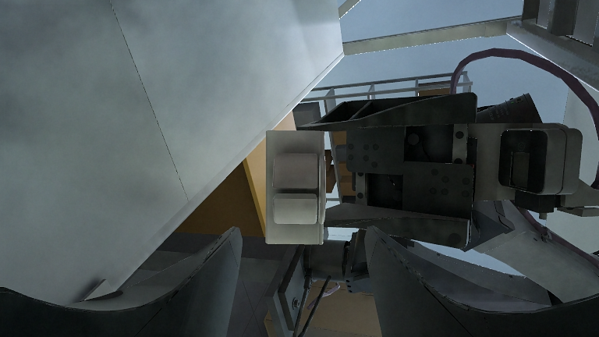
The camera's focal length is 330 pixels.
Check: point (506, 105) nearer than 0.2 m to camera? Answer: no
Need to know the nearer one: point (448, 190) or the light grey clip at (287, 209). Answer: the light grey clip at (287, 209)
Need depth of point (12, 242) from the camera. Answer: 0.162 m
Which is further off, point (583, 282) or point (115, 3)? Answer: point (583, 282)
